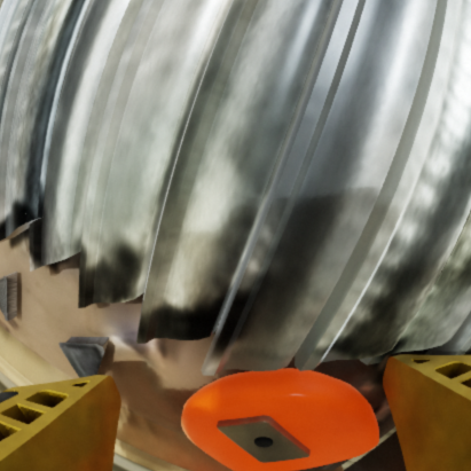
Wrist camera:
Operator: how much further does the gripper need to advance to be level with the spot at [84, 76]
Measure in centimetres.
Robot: about 0.6 centimeters
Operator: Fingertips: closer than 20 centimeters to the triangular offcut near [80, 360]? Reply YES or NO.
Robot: YES
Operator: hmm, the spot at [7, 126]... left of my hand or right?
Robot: left
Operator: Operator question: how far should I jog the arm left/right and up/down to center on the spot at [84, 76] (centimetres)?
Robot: left: 4.9 centimeters, up: 9.8 centimeters
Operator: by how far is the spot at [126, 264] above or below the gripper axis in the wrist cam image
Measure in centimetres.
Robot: up: 4.2 centimeters
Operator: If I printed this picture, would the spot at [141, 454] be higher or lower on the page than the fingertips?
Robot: lower
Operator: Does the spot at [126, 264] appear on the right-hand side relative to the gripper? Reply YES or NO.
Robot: NO
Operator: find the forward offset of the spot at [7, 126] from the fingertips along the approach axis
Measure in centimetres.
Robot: about 1.1 centimeters
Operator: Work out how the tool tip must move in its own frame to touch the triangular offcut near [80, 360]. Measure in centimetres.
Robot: left: 7.9 centimeters, down: 1.5 centimeters, forward: 2.3 centimeters
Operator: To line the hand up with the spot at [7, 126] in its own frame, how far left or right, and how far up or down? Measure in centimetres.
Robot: left: 8.6 centimeters, up: 8.9 centimeters
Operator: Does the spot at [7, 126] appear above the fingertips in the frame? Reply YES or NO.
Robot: YES
